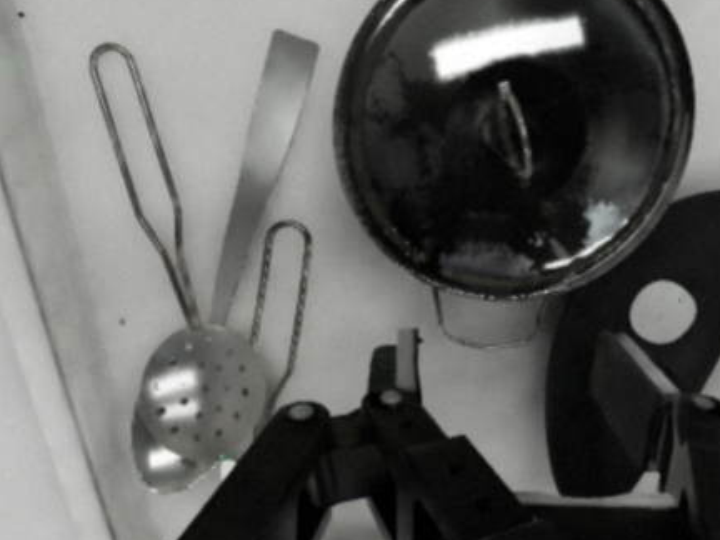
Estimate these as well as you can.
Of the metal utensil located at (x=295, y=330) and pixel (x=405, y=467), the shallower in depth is pixel (x=405, y=467).
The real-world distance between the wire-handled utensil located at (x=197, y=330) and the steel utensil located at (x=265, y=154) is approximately 7.3 cm.
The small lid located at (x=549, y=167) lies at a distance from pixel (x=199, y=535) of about 12.0 cm.
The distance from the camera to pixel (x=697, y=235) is 18.7 cm.
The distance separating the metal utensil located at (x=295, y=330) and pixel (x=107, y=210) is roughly 8.1 cm.
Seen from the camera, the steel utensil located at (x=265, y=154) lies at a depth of 19.4 cm.
